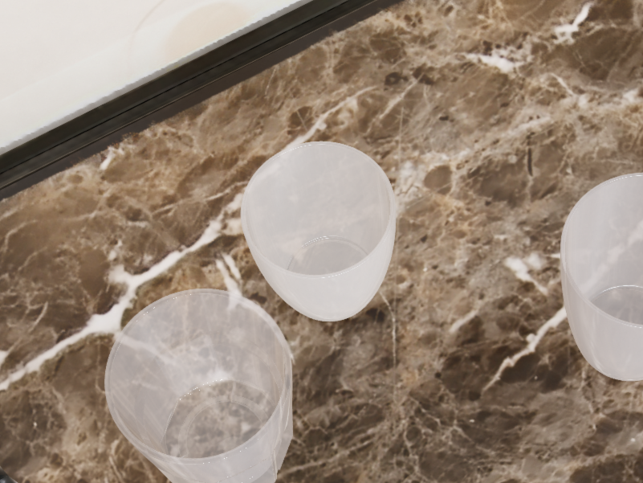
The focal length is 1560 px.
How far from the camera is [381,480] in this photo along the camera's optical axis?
2.479ft

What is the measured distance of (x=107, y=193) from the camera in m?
0.839

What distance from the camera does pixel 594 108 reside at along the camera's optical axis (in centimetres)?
83.7

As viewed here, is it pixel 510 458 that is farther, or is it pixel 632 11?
pixel 632 11

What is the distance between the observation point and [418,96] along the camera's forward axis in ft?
2.786

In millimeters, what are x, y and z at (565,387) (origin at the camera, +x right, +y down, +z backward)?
(121, 72, -768)

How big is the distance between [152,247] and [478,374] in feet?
0.605

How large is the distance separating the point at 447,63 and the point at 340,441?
225mm

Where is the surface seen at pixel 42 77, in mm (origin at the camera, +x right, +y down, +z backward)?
(-153, -90, -859)

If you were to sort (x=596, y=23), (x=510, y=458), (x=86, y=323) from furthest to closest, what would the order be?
(x=596, y=23) > (x=86, y=323) > (x=510, y=458)

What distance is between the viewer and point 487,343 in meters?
0.782

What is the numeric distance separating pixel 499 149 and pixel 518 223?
4.5 centimetres

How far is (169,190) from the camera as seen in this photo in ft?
2.744

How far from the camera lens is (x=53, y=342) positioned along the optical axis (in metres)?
0.803

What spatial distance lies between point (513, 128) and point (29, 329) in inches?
10.91

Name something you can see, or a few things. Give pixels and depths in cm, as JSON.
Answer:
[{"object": "frosted clear glass", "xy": [623, 280], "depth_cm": 78.3}]

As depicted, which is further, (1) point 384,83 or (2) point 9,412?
(1) point 384,83

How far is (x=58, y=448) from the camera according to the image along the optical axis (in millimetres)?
777
